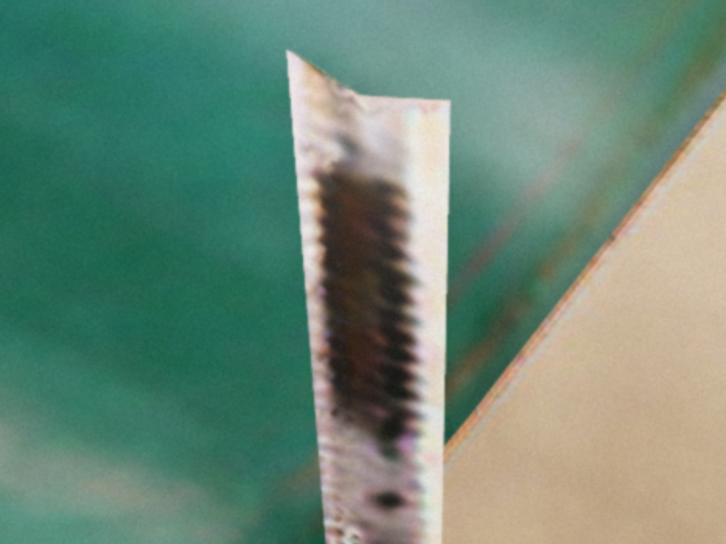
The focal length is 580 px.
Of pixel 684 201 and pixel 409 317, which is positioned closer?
pixel 409 317

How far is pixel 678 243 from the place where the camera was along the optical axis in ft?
0.352

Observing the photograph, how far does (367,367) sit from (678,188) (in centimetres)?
7.8

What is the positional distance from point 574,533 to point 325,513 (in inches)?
3.36

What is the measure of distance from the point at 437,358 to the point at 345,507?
0.070 ft

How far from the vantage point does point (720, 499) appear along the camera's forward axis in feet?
0.398

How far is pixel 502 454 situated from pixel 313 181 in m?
0.089

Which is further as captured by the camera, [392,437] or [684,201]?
[684,201]

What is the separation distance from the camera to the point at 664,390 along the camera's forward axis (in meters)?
0.116

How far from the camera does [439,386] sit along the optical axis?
0.200ft

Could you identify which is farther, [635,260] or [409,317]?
[635,260]

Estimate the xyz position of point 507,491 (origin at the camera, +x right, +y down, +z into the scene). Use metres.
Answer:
(0.032, 0.049, 0.124)

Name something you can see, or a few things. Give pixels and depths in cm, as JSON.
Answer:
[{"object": "thin white strip", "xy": [401, 156], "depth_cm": 5.5}]

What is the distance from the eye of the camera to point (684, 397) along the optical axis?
0.116m

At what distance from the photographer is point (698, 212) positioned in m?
0.105

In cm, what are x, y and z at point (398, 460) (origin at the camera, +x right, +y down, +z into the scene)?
(0.4, 2.1, 6.4)

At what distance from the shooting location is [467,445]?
4.81 inches

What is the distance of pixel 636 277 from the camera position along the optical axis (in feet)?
0.360
